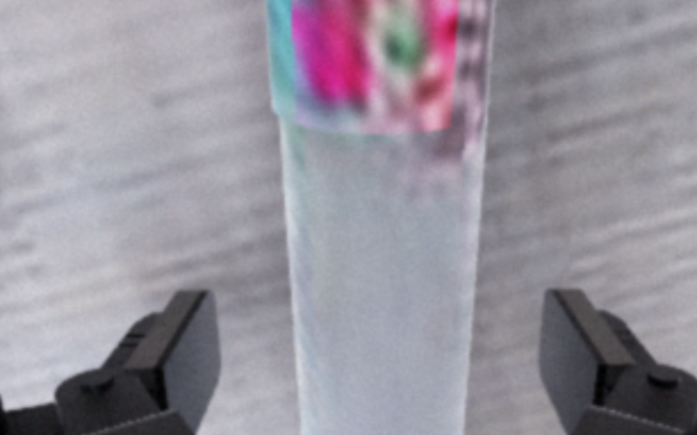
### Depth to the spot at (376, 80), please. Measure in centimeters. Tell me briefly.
It's 11.5 cm away.

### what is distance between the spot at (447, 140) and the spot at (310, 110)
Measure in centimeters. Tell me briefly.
About 2.4 cm.

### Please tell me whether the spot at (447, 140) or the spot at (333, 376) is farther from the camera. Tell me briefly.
the spot at (333, 376)

